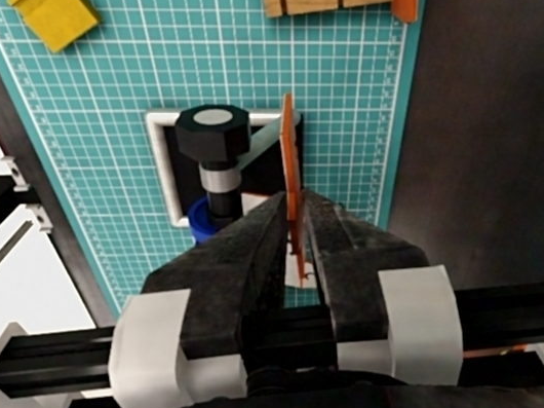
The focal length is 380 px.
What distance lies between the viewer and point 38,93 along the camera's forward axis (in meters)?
0.300

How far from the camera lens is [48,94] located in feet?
0.985

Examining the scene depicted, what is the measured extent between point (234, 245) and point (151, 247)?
0.309 meters

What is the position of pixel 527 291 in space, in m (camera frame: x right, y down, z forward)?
(0.058, 0.020, 0.079)

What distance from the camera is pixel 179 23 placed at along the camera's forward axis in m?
0.266

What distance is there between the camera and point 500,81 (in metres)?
0.277

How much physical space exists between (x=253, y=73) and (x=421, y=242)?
0.237 meters

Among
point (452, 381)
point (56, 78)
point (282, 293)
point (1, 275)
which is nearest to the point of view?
point (452, 381)

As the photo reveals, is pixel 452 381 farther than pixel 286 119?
No

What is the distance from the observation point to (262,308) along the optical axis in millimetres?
123

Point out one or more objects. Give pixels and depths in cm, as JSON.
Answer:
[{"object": "yellow block", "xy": [48, 4], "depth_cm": 25.5}, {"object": "knob", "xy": [201, 127], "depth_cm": 19.7}]

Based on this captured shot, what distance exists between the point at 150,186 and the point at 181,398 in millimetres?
291

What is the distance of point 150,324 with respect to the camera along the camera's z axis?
0.077 meters

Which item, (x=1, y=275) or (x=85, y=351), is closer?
(x=85, y=351)

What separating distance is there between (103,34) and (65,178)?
132 millimetres

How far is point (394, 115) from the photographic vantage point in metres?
0.296

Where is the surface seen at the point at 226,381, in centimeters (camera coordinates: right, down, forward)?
(-0.8, 3.4, 7.3)

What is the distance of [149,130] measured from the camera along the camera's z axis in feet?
0.979
